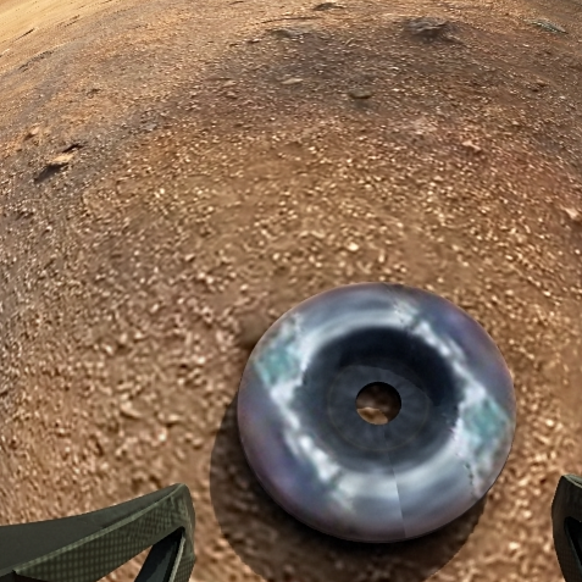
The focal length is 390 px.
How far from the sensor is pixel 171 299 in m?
0.170

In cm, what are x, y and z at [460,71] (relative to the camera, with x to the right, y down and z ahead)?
(13.5, -17.8, 26.0)

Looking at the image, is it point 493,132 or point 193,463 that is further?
point 493,132

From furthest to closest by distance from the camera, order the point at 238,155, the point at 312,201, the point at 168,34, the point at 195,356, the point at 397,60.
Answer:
1. the point at 168,34
2. the point at 397,60
3. the point at 238,155
4. the point at 312,201
5. the point at 195,356

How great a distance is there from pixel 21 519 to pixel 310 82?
0.323m

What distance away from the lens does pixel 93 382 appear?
0.150m

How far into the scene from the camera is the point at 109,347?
0.159 meters

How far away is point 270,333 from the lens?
5.60 inches

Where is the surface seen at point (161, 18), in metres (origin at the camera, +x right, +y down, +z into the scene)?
(-0.212, -0.395, 0.465)

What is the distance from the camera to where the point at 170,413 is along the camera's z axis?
0.140m

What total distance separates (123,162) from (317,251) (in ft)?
0.511

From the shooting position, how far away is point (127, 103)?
0.294 m

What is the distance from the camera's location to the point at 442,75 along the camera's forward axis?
25.9 cm

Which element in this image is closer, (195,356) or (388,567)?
(388,567)

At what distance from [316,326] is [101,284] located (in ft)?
0.365

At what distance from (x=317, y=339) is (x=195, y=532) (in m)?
0.082

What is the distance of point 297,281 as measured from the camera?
16.7cm
